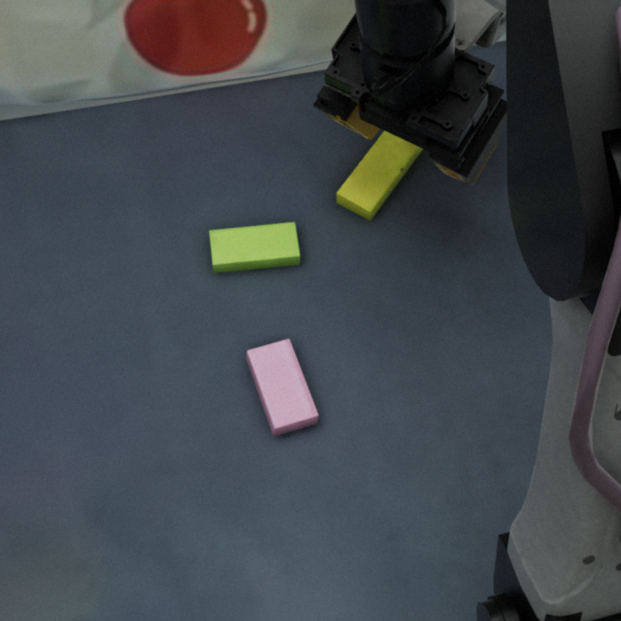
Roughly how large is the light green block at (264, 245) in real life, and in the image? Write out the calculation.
Physical span ~ 6.2 cm
Edge pixels: (211, 251), (297, 243)
Apparent span = sqrt((297 - 211)**2 + (251 - 243)**2) = 86 px
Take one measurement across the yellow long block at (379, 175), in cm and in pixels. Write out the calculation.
Physical span ~ 3.2 cm
Edge pixels: (360, 161), (394, 187)
Apparent span = sqrt((394 - 360)**2 + (187 - 161)**2) = 43 px
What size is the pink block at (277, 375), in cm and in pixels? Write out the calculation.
Physical span ~ 6.4 cm
Edge pixels: (267, 344), (297, 429)
Apparent span = sqrt((297 - 267)**2 + (429 - 344)**2) = 90 px
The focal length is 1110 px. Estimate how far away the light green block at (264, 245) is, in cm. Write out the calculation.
Depth = focal length * physical span / apparent span = 1110 * 6.2 / 86 = 80.0 cm
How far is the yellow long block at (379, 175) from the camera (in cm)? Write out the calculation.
Depth = focal length * physical span / apparent span = 1110 * 3.2 / 43 = 82.6 cm
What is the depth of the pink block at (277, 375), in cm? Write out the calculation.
Depth = focal length * physical span / apparent span = 1110 * 6.4 / 90 = 78.9 cm
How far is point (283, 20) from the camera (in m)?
0.838
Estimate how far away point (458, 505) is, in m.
0.713
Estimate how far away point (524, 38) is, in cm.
35.2
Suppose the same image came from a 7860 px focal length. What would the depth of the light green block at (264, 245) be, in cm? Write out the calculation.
Depth = focal length * physical span / apparent span = 7860 * 6.2 / 86 = 566.7 cm
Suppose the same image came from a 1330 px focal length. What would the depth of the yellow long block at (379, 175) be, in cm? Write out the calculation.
Depth = focal length * physical span / apparent span = 1330 * 3.2 / 43 = 99.0 cm
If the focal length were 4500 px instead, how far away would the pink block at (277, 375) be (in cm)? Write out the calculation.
Depth = focal length * physical span / apparent span = 4500 * 6.4 / 90 = 320.0 cm
